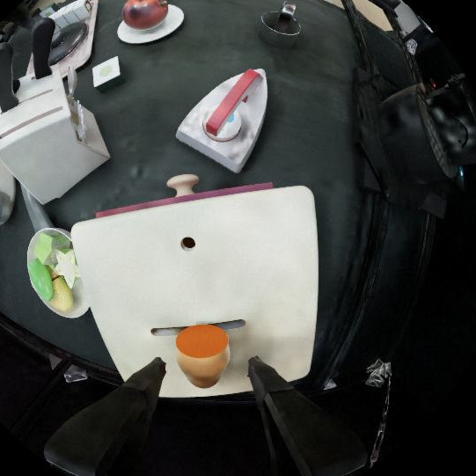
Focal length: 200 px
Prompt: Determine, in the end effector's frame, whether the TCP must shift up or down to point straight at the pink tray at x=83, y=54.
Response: Up

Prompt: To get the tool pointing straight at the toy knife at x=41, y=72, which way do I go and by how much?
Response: 13.1 centimetres to the left; 19.0 centimetres up

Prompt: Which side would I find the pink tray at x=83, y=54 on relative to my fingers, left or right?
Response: Left

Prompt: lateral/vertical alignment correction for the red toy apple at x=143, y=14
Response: 8.3 centimetres to the left; 30.9 centimetres up

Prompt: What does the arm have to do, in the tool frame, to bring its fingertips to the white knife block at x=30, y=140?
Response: 12.7 centimetres to the left; 13.1 centimetres up; 4.0 centimetres forward

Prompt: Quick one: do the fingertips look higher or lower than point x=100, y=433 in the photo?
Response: Higher

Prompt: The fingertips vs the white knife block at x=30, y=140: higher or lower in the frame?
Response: Lower

